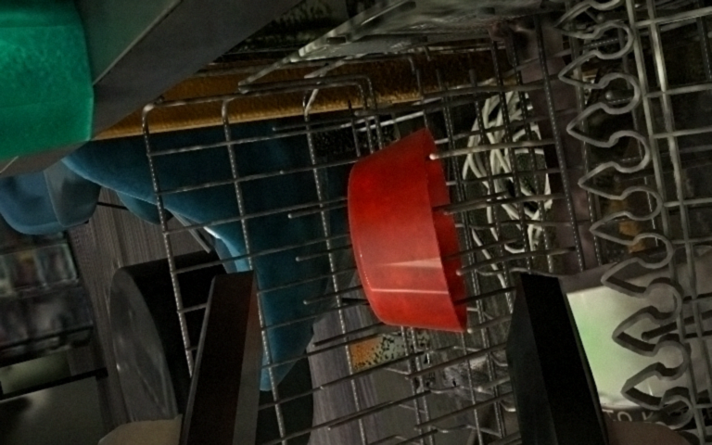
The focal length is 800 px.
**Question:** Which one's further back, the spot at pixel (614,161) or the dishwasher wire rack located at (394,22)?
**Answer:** dishwasher wire rack located at (394,22)

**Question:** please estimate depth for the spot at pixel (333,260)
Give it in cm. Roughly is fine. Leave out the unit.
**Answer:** 69

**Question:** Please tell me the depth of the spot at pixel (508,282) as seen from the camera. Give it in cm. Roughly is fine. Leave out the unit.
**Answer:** 50

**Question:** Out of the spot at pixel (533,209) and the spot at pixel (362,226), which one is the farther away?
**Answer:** spot at pixel (533,209)

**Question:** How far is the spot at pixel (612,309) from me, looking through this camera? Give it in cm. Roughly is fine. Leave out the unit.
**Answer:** 34

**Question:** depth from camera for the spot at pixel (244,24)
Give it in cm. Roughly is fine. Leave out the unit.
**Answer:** 25

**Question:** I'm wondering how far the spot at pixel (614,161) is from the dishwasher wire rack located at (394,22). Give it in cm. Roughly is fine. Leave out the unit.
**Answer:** 21

